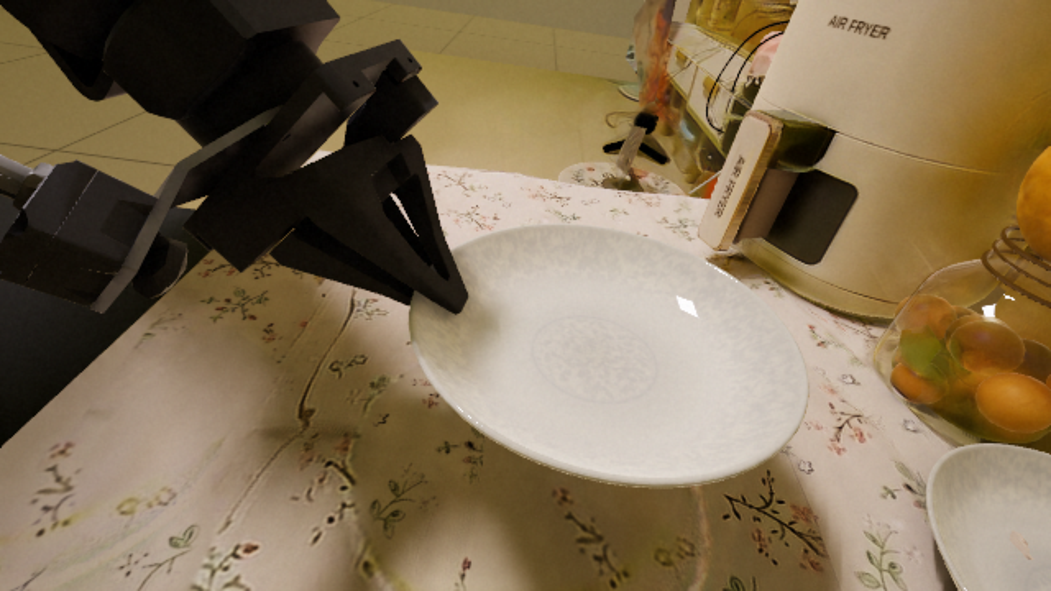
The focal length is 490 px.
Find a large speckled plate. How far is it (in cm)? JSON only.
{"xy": [647, 394], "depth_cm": 21.2}
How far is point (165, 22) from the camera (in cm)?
15.0
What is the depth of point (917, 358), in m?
0.31
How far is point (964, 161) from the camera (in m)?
0.33
